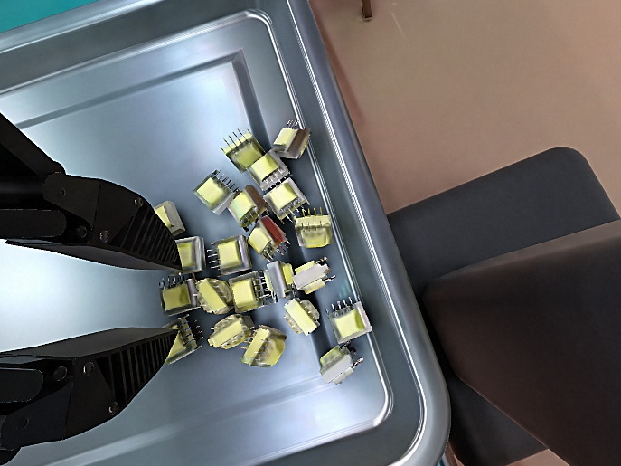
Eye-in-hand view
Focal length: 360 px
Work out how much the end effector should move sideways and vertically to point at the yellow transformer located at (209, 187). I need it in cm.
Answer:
right: 2.0 and up: 5.6
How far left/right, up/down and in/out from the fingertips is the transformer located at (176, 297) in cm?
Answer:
right: 0.7, up: 0.1 and forward: 0.8
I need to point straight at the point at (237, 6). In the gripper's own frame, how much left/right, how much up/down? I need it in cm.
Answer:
right: 2.4 and up: 17.5
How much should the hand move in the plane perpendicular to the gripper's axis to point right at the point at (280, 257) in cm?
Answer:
right: 5.5 and up: 2.1
